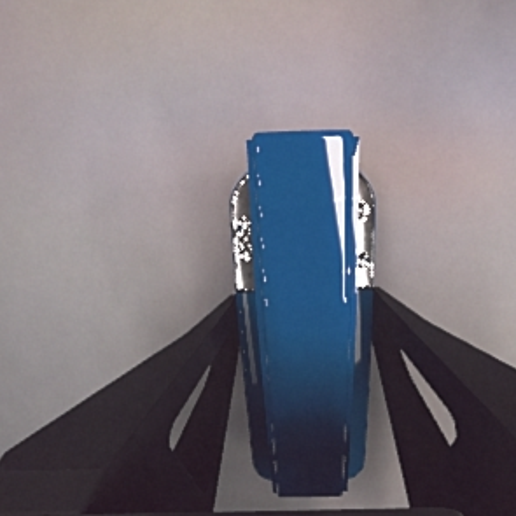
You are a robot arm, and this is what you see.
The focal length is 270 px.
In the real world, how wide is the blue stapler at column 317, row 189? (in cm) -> Close to 5.4 cm.
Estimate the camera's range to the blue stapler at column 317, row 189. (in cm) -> 6.0 cm from the camera.
